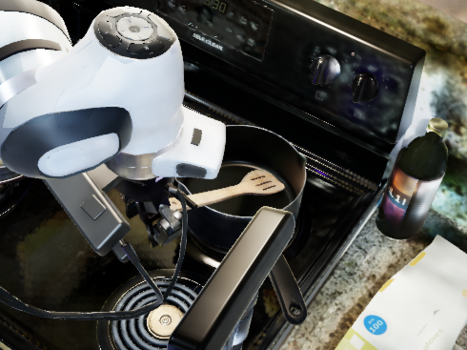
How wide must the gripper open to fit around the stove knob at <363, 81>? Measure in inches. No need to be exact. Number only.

2

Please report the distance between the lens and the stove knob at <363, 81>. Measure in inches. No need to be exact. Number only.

43

